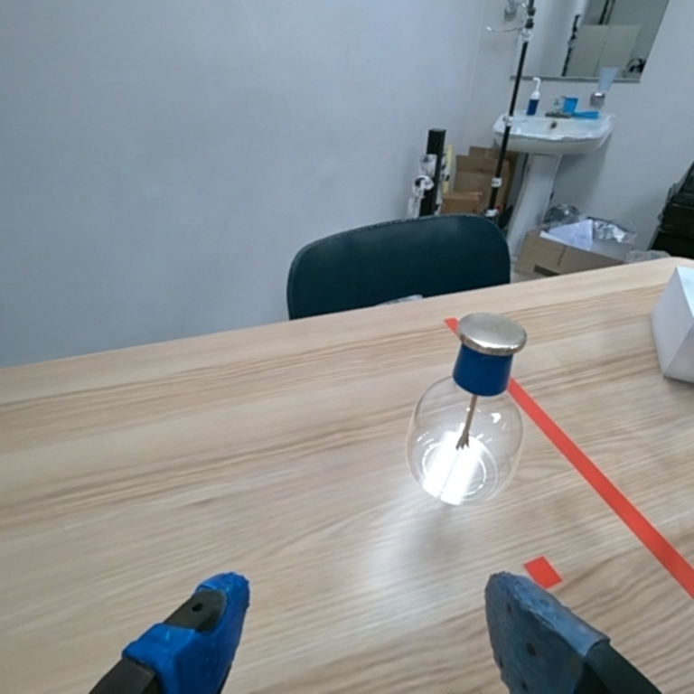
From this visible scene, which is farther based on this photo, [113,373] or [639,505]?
[113,373]

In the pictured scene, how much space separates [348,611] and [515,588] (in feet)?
0.754

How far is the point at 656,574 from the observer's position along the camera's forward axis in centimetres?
29.1

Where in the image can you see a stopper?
(486, 331)

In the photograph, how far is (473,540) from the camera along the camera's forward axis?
31.0cm

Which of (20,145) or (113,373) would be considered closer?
(113,373)

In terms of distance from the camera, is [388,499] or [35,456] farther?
[35,456]

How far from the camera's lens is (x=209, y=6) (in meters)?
0.814

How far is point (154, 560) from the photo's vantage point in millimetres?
298

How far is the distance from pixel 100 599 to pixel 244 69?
42.61 inches

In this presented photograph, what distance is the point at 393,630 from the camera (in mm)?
262

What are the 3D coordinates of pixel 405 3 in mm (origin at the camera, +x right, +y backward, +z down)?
(214, -1415, -1262)

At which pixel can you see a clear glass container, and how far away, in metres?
[462,453], 0.288 metres

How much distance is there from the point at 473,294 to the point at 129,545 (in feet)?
1.794

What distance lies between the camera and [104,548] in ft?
1.001

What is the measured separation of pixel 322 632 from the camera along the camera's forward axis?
0.262 metres

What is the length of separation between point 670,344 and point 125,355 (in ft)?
2.220

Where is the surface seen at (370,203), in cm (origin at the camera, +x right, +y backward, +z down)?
(10.1, -168.5, -62.6)

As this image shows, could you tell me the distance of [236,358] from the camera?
1.612 feet
